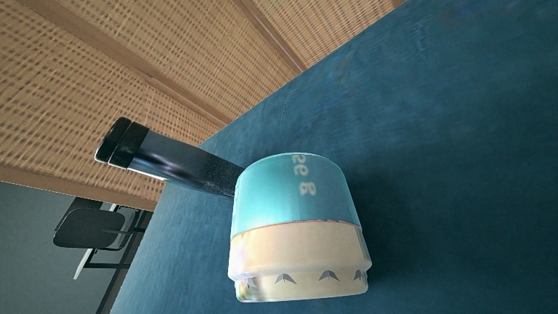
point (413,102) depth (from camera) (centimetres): 11
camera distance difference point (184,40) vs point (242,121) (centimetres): 38
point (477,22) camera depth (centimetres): 10
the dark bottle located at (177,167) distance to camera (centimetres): 15
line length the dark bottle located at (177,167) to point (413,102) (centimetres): 18
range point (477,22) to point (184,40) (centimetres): 84
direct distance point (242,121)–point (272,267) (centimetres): 27
